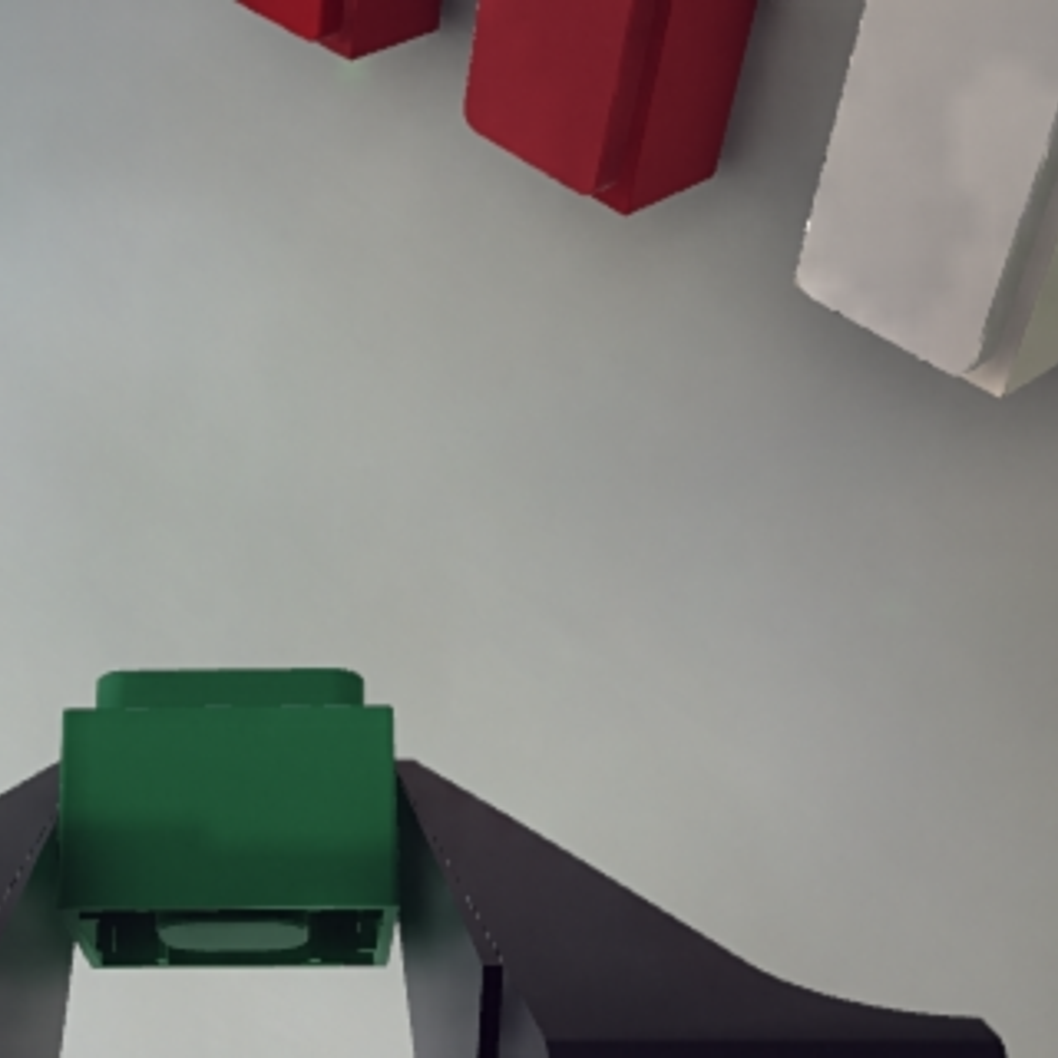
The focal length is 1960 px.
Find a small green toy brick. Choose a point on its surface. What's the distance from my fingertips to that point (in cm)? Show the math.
Where the fingertips would meet: at (238, 796), depth ≈ 20.7 cm
Small green toy brick: at (272, 798), depth ≈ 18.3 cm
Ahead = object depth - fingertip depth = 18.3 - 20.7 = -2.4 cm
Right of the fingertips ≈ 0.3 cm
Down from the fingertips ≈ -0.3 cm
Straight-line distance = √(ahead² + right² + down²) = √((-2.4)² + 0.3² + (-0.3)²) = 2.4 cm
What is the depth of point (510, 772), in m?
0.382
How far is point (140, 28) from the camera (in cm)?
38.1
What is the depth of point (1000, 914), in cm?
29.6
